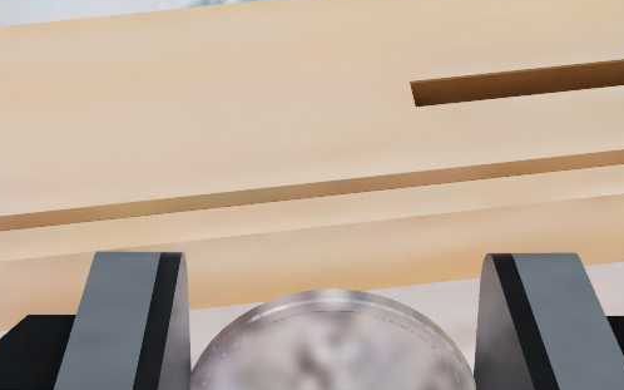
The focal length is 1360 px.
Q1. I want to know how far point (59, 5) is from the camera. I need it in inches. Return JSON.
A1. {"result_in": 20.1}

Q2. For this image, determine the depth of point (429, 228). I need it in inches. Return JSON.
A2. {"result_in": 6.2}

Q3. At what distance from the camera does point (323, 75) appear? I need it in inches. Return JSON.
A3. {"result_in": 6.7}

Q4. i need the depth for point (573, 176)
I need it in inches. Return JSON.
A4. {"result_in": 6.3}

